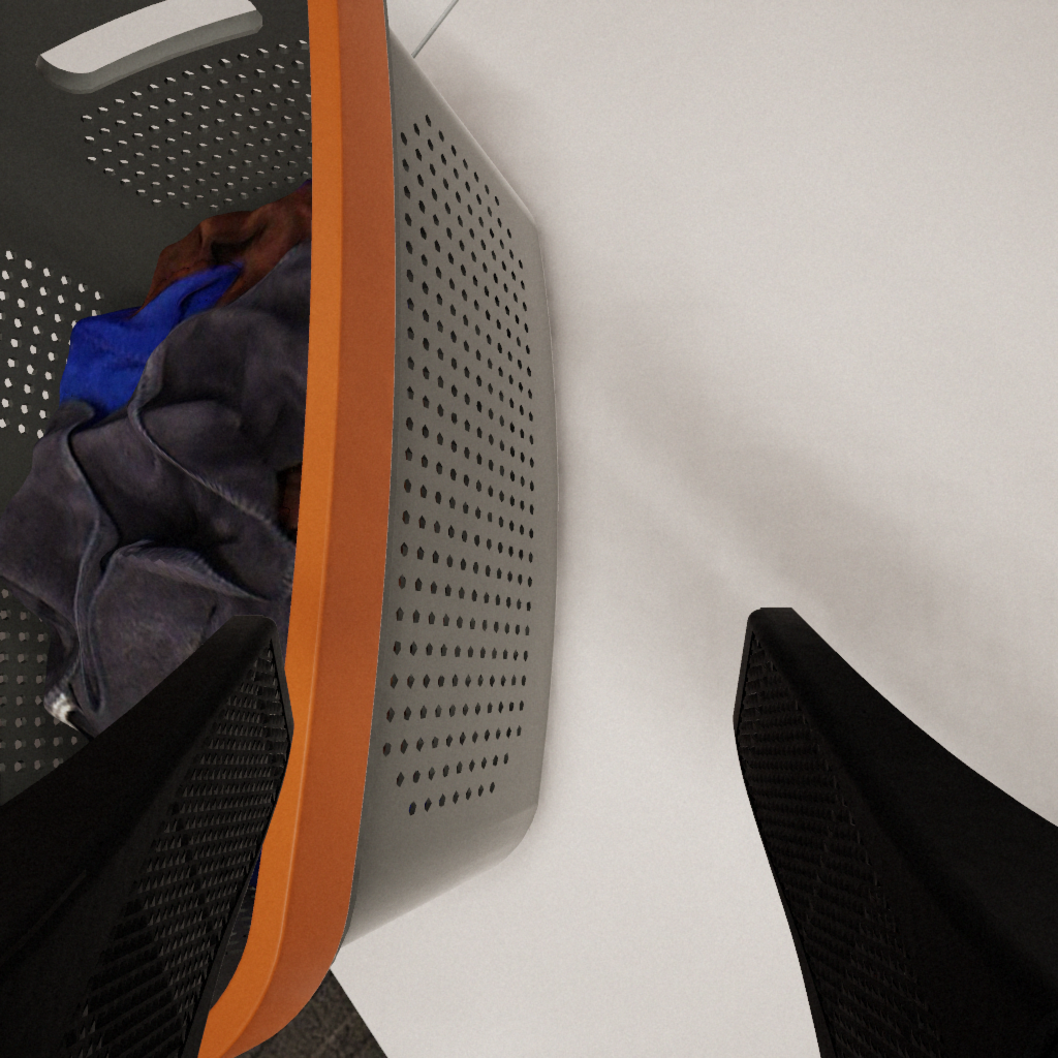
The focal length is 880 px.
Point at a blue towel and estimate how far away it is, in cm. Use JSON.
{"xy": [128, 340], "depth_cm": 41.0}
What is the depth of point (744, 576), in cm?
37.1
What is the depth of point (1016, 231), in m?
0.349
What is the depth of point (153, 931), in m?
0.083
